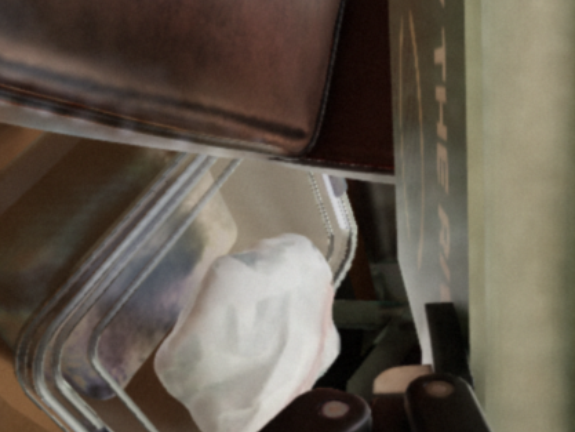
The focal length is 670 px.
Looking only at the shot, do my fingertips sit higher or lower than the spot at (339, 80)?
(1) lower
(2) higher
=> (1)
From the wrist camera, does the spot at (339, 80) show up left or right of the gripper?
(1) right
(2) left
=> (2)
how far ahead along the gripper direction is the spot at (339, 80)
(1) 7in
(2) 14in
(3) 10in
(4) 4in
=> (2)
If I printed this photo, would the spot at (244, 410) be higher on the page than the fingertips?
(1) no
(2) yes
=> (1)
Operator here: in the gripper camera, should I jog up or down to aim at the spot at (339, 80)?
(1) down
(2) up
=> (2)
